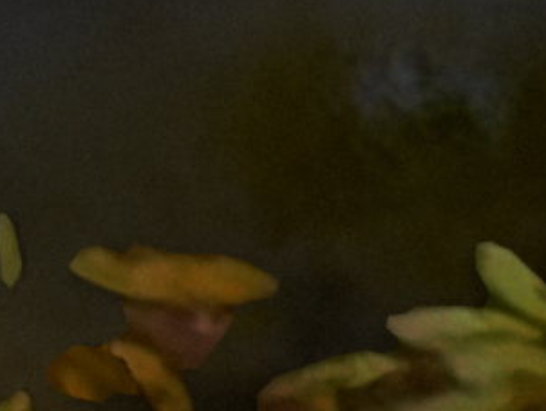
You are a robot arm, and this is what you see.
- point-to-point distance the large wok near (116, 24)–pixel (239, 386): 119 mm
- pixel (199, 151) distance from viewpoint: 120 mm
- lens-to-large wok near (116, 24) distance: 107 mm
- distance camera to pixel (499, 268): 122 mm
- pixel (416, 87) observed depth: 122 mm
